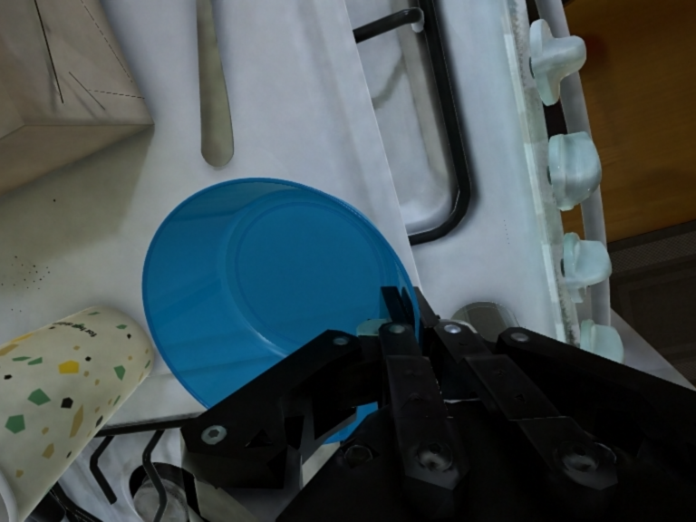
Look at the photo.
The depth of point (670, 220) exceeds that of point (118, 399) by 0.883 metres.
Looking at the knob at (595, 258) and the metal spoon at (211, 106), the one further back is the knob.
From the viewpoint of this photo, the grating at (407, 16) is 0.182 metres away.
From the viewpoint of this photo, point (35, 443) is 0.161 metres away.
